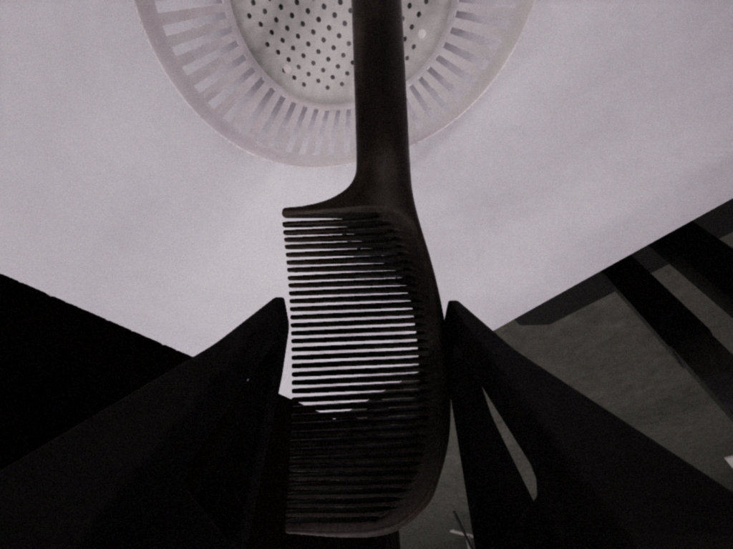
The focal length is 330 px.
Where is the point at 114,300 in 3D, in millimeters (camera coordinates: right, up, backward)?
(-246, -25, -325)

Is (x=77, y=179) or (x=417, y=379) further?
(x=77, y=179)

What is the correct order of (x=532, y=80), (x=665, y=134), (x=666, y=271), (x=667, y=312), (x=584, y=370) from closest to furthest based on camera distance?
(x=532, y=80) → (x=665, y=134) → (x=667, y=312) → (x=666, y=271) → (x=584, y=370)

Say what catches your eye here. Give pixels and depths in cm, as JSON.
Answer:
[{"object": "white slatted basket", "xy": [323, 100], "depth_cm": 21.5}, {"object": "dark brown comb", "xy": [382, 206], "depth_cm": 11.0}]

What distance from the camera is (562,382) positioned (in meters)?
0.064

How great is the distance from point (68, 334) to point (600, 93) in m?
1.282

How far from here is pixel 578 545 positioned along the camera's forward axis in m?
0.045

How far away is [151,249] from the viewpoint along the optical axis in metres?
0.289

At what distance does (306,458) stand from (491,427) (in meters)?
0.057

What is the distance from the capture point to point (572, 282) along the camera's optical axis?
32.9cm

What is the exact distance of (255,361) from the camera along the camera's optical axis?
85 millimetres

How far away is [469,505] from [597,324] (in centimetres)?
157.9

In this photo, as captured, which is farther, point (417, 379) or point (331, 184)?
point (331, 184)

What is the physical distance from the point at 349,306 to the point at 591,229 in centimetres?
27.5

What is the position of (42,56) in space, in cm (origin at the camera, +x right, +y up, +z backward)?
(-19.3, 13.0, -19.8)

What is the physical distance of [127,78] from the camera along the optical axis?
0.206 metres

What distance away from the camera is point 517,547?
63 millimetres

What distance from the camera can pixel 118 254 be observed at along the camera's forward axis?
0.291 meters
